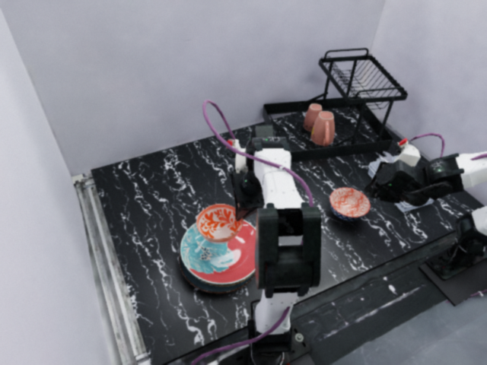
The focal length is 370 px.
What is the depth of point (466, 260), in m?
0.981
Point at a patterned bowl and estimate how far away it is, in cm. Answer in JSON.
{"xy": [345, 200], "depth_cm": 114.4}
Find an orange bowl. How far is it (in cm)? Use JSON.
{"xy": [211, 226], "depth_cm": 93.5}
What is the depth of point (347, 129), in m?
1.439
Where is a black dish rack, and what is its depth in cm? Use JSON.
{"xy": [295, 157], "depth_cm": 124.2}
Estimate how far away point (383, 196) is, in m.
0.977
